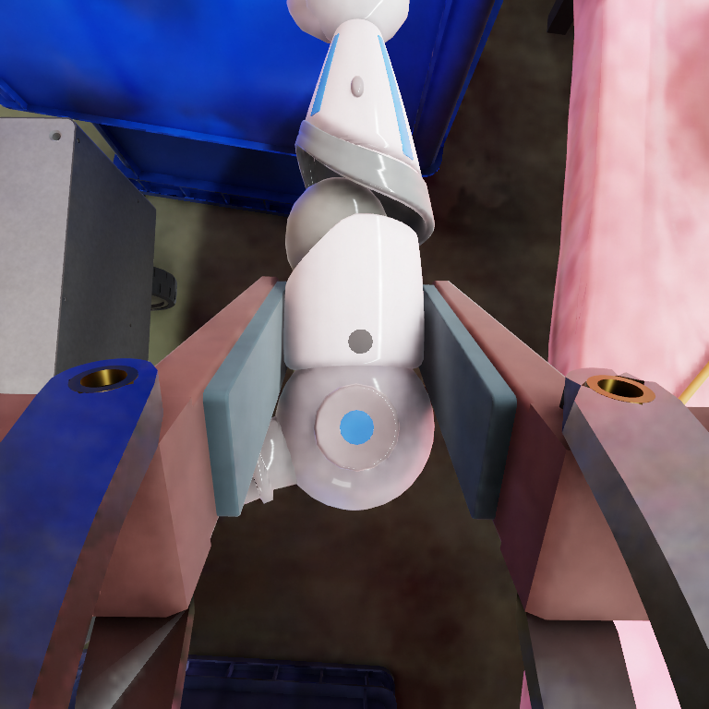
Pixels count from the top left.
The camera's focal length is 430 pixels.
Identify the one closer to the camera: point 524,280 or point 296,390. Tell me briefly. Pretty sure it's point 296,390.
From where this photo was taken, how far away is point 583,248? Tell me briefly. About 161 millimeters from the camera.
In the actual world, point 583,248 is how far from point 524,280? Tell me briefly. The distance is about 746 millimeters.
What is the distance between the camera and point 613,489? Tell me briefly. Estimated at 31 millimeters.
